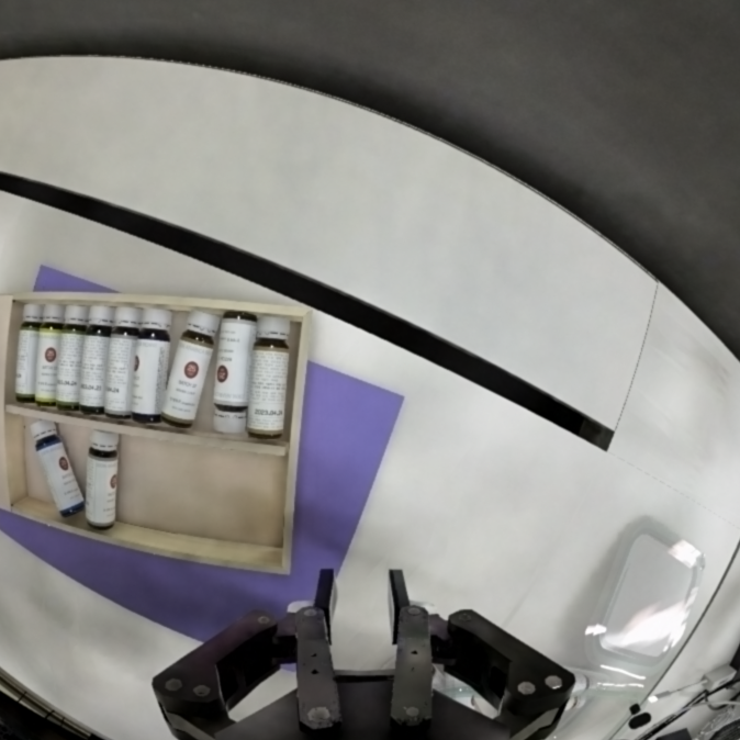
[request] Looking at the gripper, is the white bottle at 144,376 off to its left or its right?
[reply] left
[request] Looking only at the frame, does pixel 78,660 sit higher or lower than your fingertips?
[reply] lower
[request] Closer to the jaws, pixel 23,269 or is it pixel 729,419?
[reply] pixel 23,269
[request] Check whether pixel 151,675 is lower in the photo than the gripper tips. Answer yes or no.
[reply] yes
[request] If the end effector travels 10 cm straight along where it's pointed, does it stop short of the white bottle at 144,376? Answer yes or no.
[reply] no
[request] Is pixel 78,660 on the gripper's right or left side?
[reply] left
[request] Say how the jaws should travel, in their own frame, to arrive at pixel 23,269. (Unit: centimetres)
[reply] left: 29.9, then up: 20.4, then forward: 7.7
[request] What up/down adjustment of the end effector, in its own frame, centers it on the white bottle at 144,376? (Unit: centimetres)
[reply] up: 10.5
